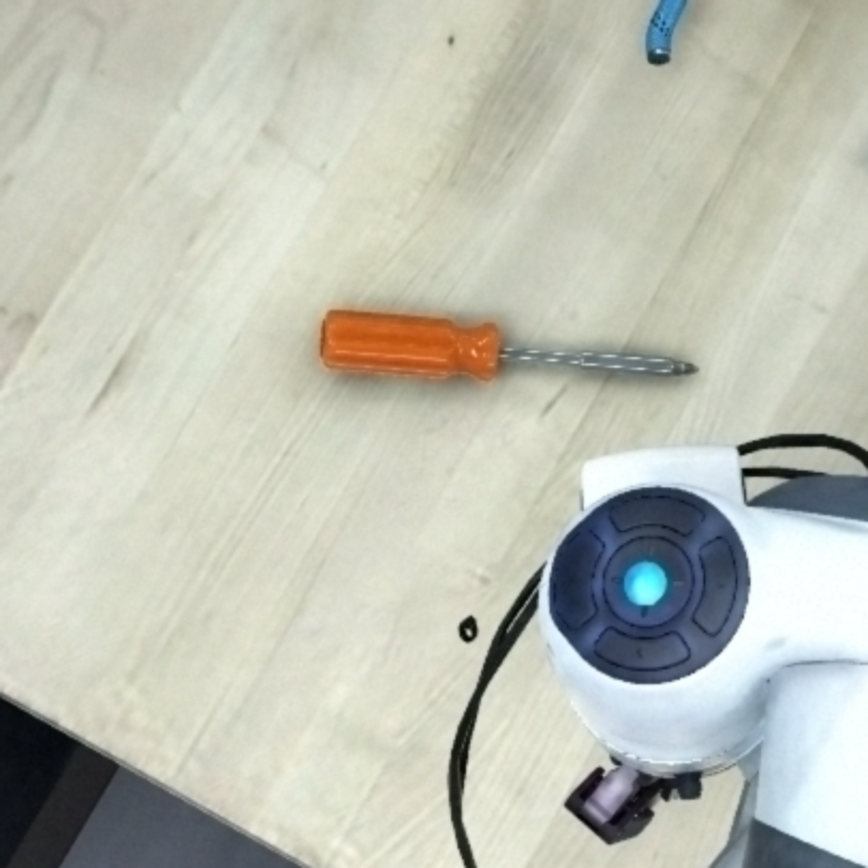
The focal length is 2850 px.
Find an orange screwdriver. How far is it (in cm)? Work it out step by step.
Pixel: (388, 345)
Edge pixels: (320, 338), (698, 369)
Span in pixels = √((698 - 320)² + (369 - 338)²) = 379 px
Real span ≈ 19.2 cm
Distance = focal length × real span / span in pixels = 2850 × 19.2 / 379 = 144.4 cm
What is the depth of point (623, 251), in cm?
144.8
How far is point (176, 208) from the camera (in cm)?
142.0
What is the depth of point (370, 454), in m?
1.413
